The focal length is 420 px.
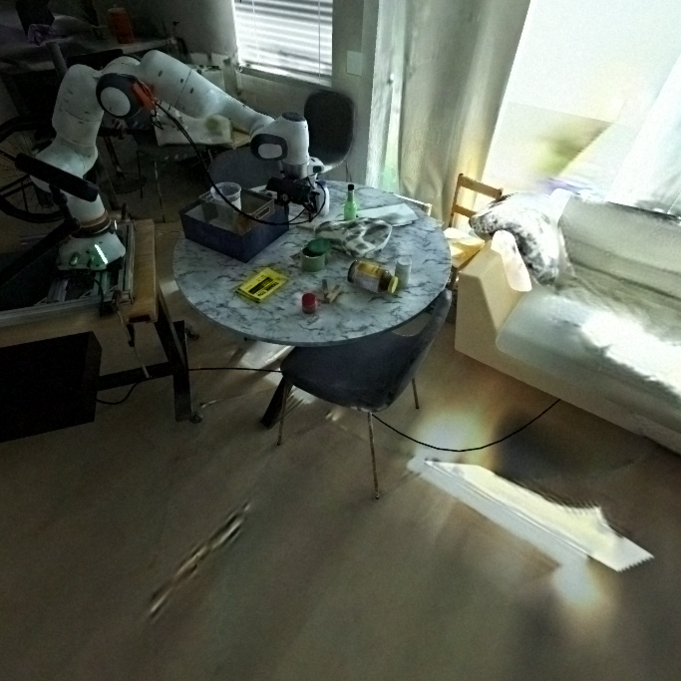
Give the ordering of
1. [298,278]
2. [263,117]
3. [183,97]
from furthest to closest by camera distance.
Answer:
[298,278] > [263,117] > [183,97]

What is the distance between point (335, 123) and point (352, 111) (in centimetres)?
16.3

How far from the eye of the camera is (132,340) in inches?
53.92

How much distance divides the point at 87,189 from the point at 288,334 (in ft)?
2.28

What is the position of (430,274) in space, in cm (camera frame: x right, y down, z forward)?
(31.6, -23.3, 146.9)

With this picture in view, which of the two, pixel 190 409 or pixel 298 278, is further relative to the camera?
pixel 190 409

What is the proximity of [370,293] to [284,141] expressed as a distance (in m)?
0.54

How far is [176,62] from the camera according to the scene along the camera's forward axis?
1034 millimetres

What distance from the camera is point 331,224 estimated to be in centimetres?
153.1

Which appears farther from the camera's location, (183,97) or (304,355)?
(304,355)

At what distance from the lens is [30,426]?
1.63m

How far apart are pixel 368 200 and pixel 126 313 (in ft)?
3.58

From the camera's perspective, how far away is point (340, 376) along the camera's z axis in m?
1.52

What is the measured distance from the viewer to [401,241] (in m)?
1.60

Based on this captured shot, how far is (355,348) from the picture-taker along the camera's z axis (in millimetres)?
1619

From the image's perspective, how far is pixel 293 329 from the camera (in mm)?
1265

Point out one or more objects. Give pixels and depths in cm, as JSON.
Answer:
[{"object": "chair", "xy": [341, 376], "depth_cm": 152.3}, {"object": "dark blue box", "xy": [194, 220], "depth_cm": 147.3}]

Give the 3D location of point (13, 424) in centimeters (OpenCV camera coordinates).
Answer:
(-127.8, 32.7, 159.4)
